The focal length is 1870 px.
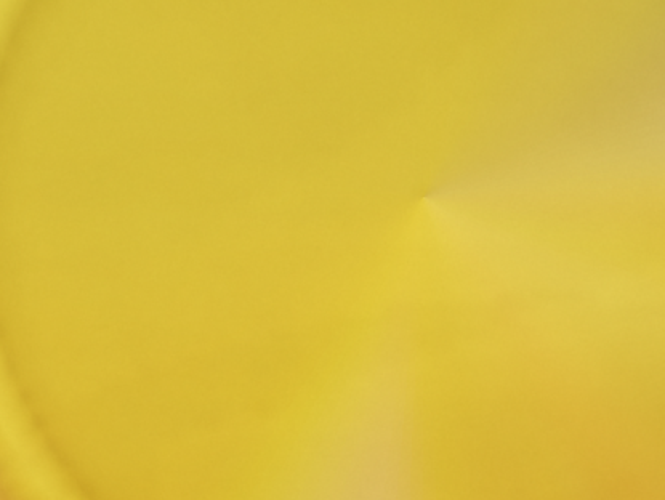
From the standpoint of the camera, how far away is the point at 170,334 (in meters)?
0.105

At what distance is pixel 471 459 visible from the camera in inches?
4.04

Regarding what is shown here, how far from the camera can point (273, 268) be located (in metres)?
0.105

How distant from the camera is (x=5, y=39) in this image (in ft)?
0.352

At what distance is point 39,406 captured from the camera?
0.105 meters

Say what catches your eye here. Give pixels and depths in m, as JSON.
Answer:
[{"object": "yellow cylinder", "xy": [470, 370], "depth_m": 0.103}]

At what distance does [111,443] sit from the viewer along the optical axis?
10.5 cm
